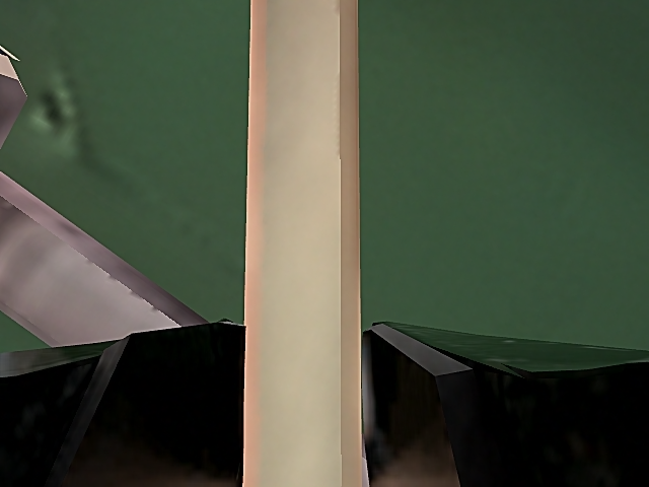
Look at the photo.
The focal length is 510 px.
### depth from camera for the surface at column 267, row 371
0.074 meters

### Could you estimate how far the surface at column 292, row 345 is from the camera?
0.073 meters

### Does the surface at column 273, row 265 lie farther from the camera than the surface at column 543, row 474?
Yes

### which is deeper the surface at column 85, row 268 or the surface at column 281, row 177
The surface at column 85, row 268

